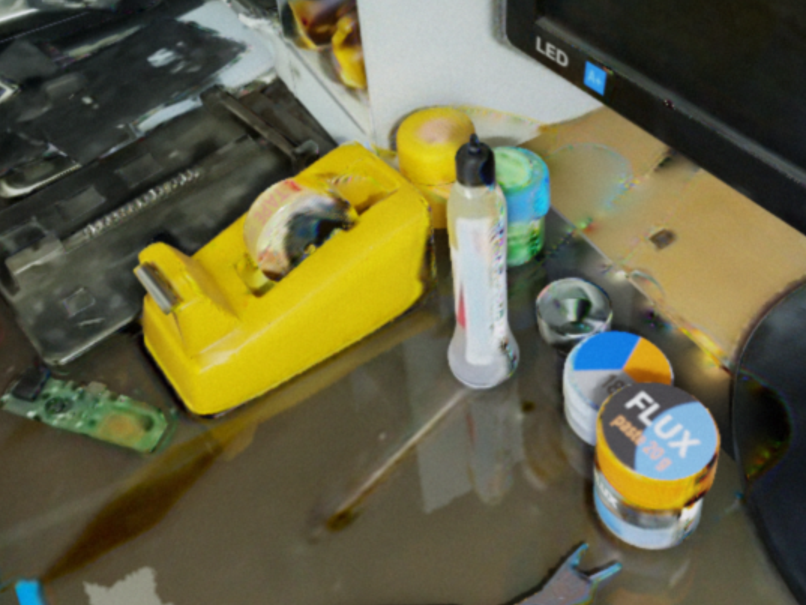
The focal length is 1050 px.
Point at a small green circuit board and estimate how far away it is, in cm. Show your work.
Location: (131, 431)
Opposite edges: (78, 433), (93, 381)
Size in pixels = sqrt((93 - 78)^2 + (433 - 381)^2) = 54 px
Physical size: about 2.0 cm
Depth = focal length * physical size / size in pixels = 1050 * 2.0 / 54 = 38.9 cm
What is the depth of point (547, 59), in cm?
36.2
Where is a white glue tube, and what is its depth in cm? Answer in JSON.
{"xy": [472, 255], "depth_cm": 31.9}
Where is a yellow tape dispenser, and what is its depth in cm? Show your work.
Location: (330, 304)
Opposite edges: (150, 351), (424, 198)
Size in pixels = sqrt((424 - 150)^2 + (351 - 198)^2) = 314 px
Physical size: about 11.3 cm
Depth = focal length * physical size / size in pixels = 1050 * 11.3 / 314 = 37.8 cm
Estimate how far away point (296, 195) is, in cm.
36.2
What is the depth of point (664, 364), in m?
0.33
